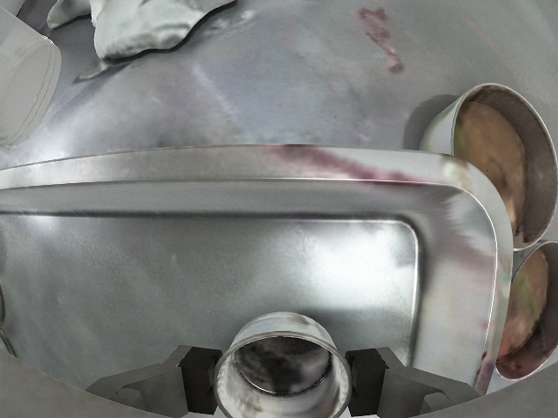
camera distance difference point 256,345 vs point 480,317 = 2.7 cm
camera range to the small silver cup located at 264,353 = 9.1 cm
point 450,81 distance from lens = 10.3 cm
point 264,231 camera distance = 10.2 cm
